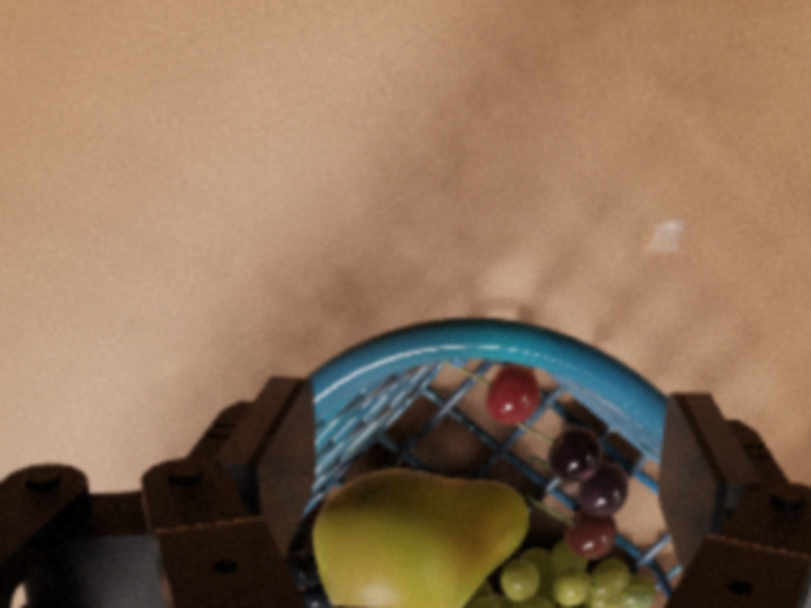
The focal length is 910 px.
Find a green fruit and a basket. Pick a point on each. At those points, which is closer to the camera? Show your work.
Green fruit: pixel (372, 522), depth ~ 31.9 cm
Basket: pixel (397, 367), depth ~ 18.6 cm
Depths: 18.6 < 31.9
Closer to the camera: basket
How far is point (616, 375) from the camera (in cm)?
18.6
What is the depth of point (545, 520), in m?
0.384
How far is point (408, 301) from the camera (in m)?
0.365
